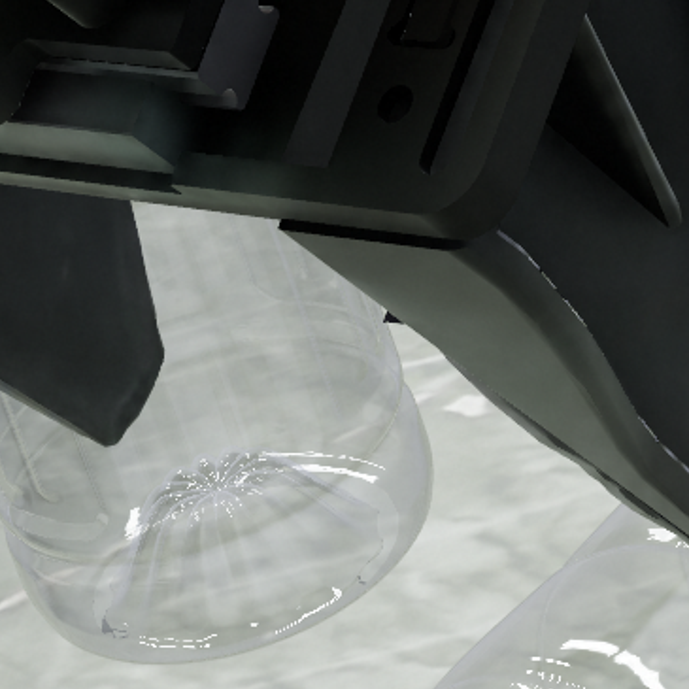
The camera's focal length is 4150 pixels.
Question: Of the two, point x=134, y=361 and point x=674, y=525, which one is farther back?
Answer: point x=134, y=361

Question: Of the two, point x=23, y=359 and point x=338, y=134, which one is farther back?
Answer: point x=23, y=359

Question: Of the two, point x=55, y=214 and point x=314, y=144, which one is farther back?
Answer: point x=55, y=214

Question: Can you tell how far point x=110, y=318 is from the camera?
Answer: 45 centimeters

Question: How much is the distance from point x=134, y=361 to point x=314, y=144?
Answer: 12 centimeters

